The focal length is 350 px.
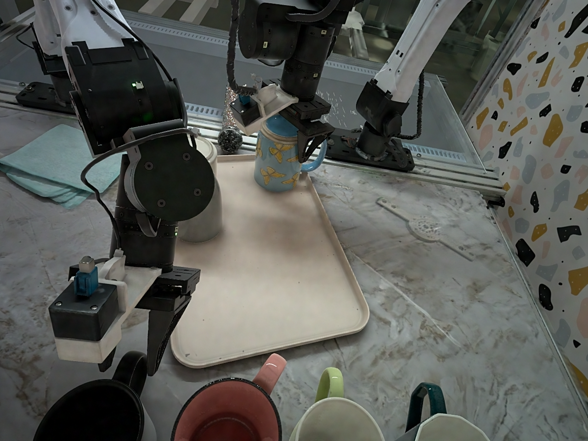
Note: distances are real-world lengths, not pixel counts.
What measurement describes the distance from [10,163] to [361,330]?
59.9cm

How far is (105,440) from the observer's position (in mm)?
346

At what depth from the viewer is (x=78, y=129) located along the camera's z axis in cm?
65.4

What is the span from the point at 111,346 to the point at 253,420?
19.0 centimetres

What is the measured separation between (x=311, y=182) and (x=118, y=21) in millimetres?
410

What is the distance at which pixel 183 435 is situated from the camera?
311mm

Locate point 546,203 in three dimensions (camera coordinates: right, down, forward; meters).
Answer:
(0.484, -0.032, 0.663)

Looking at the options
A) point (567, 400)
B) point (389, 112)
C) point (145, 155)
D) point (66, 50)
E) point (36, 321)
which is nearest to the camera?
point (145, 155)

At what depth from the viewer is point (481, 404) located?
44.6 cm

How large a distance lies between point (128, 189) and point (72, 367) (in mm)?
263

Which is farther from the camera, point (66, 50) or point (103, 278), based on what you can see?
point (66, 50)

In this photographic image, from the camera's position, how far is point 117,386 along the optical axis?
0.304m

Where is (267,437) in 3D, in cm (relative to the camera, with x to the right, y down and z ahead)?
(-2.6, 20.9, 33.2)

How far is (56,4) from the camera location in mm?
287

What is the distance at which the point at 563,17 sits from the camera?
69.6 centimetres

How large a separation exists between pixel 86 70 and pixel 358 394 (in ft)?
1.449

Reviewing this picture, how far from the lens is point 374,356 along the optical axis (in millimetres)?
462

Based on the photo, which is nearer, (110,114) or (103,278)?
(103,278)

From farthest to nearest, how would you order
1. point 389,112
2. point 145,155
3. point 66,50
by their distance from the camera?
point 389,112
point 66,50
point 145,155

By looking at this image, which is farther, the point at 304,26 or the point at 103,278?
the point at 304,26

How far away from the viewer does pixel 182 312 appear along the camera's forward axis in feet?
1.156

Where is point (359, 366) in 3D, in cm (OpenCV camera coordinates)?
(8.5, 19.0, 45.0)

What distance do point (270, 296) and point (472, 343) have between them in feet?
0.988
